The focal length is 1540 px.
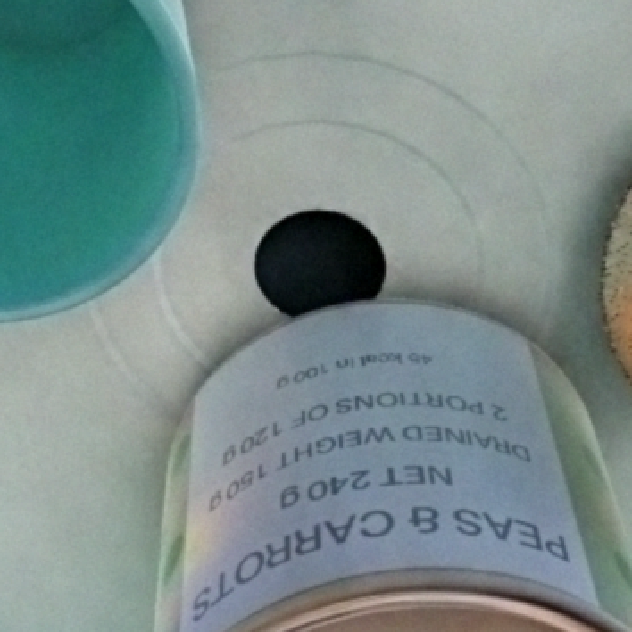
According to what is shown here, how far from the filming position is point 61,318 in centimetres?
21.3

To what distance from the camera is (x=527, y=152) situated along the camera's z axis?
202 millimetres

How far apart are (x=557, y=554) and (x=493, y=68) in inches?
2.50

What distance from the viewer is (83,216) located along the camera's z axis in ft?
0.51

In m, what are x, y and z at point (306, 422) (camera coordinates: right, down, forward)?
(-0.001, 0.013, 0.188)

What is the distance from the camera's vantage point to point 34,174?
0.17 metres

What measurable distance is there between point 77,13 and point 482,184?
57 mm

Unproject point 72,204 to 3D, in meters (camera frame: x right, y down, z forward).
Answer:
(-0.025, -0.011, 0.159)

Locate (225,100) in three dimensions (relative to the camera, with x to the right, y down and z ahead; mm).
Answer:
(-11, -27, 197)

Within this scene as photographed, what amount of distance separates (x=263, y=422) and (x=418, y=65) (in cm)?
4.9

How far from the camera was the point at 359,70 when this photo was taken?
196mm

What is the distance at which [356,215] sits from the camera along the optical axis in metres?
0.21

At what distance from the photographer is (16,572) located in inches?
9.29

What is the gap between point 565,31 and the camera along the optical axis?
193mm

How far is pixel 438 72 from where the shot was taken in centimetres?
19.5
